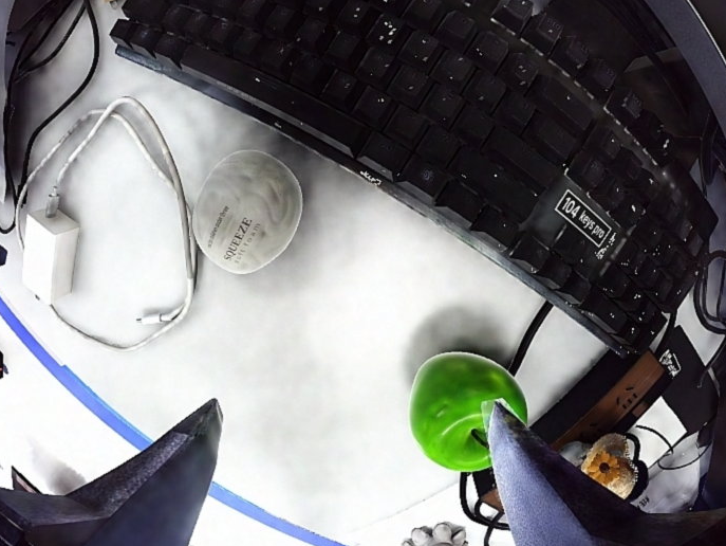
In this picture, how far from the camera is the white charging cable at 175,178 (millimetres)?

165 mm or so.

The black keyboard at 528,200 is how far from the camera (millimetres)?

Roughly 160 mm.

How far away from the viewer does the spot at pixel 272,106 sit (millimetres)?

Around 155 mm.

